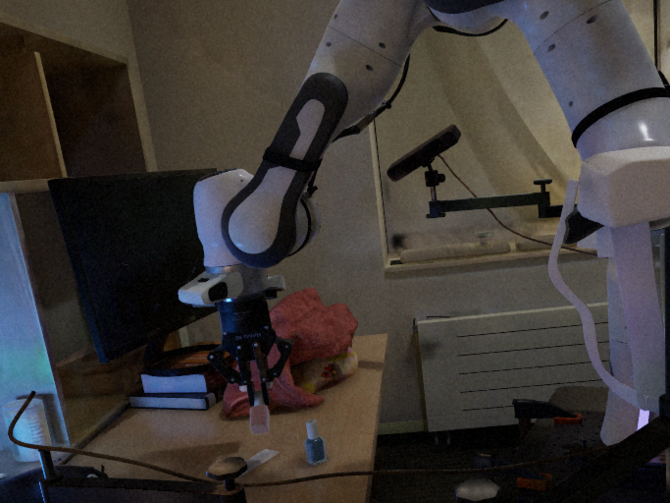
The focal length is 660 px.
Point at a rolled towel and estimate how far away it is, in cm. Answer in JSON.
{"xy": [491, 250], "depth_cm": 266.3}
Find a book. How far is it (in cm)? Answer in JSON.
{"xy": [192, 400], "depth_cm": 135.1}
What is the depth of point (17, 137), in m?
1.263
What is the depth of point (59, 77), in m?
1.651
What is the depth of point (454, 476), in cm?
252.2
